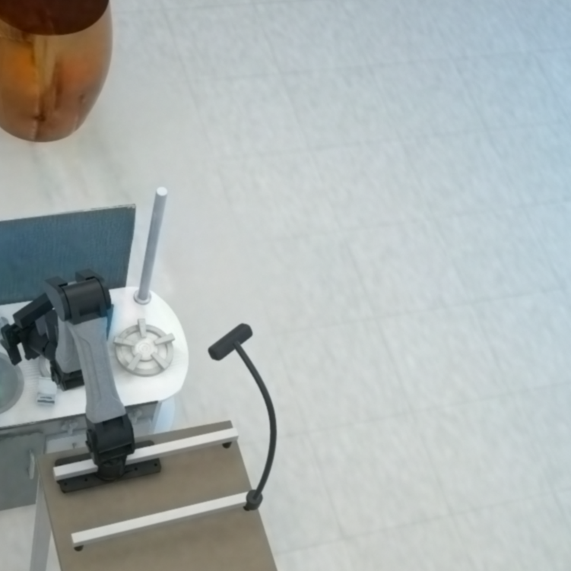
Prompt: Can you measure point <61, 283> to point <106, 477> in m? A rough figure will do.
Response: 0.4 meters.

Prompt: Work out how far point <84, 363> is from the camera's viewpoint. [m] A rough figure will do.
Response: 2.3 meters.

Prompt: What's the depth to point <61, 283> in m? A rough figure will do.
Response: 2.3 meters.

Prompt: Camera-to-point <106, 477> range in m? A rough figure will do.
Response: 2.4 meters.

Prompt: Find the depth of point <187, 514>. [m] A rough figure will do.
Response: 2.3 meters.

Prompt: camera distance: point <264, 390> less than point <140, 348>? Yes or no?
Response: Yes.

